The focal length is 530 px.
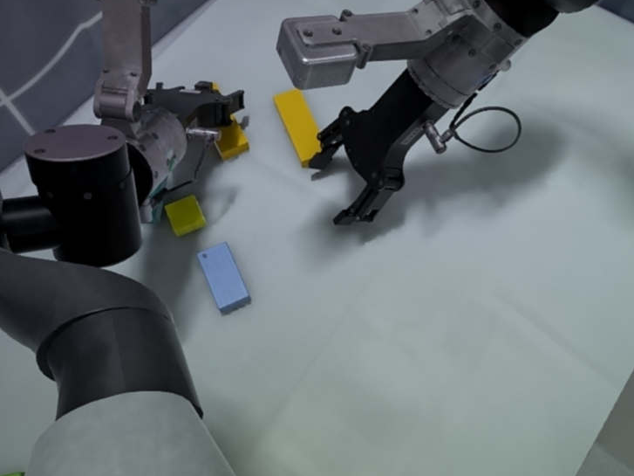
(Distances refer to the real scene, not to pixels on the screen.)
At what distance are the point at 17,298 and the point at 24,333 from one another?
19 mm

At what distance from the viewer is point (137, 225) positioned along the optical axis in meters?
0.35

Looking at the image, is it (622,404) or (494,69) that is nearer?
(494,69)

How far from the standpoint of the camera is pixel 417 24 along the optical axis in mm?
356

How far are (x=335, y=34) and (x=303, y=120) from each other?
0.741ft

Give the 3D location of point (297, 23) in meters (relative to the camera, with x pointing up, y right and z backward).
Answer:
(0.136, -0.012, -0.333)

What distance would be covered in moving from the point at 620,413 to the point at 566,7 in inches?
41.63

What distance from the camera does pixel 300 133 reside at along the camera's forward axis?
21.64 inches

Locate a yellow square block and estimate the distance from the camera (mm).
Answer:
(181,219), 512 mm

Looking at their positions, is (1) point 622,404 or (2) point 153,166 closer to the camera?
(2) point 153,166

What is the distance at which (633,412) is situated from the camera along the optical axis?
3.726ft

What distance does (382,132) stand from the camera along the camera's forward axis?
1.468 ft

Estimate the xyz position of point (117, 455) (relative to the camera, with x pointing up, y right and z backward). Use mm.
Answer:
(-79, -73, -193)

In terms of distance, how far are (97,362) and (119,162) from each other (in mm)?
135

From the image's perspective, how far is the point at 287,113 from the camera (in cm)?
56.0

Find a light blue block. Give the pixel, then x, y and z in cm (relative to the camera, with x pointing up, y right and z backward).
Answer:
(210, 261), at (-2.2, -9.9, -49.3)

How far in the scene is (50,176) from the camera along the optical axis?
304mm

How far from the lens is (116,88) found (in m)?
0.37

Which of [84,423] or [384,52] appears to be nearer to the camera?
[84,423]
